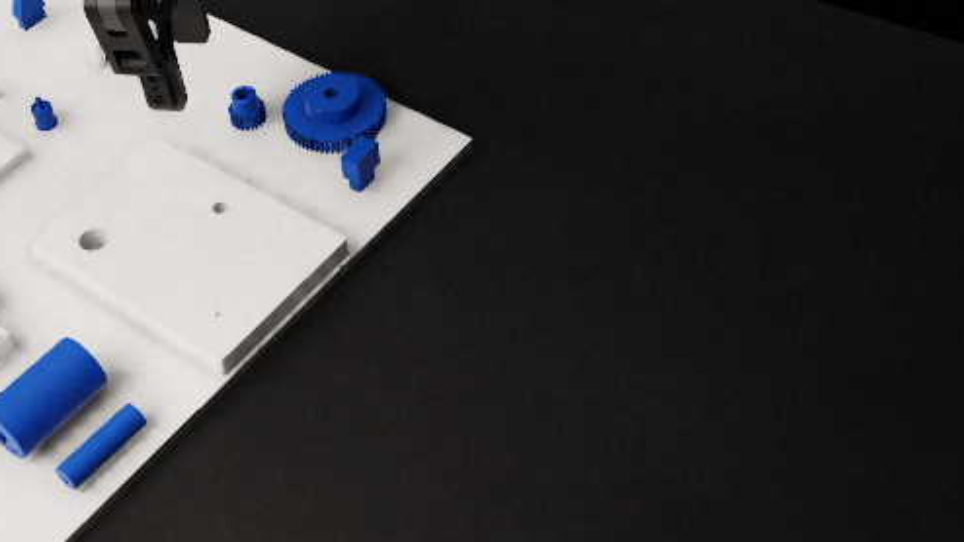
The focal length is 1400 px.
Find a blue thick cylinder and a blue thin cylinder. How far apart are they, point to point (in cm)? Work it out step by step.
Blue thick cylinder: at (79, 375), depth ≈ 70.8 cm
Blue thin cylinder: at (114, 439), depth ≈ 69.9 cm
Gap across the image ≈ 3.7 cm
Depth gap = 70.8 - 69.9 = 0.9 cm
Distance = √(gap across the image² + depth gap²) = √(3.7² + 0.9²) = 3.8 cm
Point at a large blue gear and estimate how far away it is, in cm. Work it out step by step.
Pixel: (340, 96)
Edge pixels: (284, 122), (386, 102)
Span in the image = √((386 - 284)² + (122 - 102)²) = 104 px
Real span ≈ 6.2 cm
Depth = focal length · real span / span in the image = 1400 · 6.2 / 104 = 83.5 cm
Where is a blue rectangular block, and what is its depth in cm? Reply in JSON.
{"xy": [354, 166], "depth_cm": 78.9}
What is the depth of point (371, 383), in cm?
72.9
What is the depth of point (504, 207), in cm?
79.9
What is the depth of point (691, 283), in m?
0.750
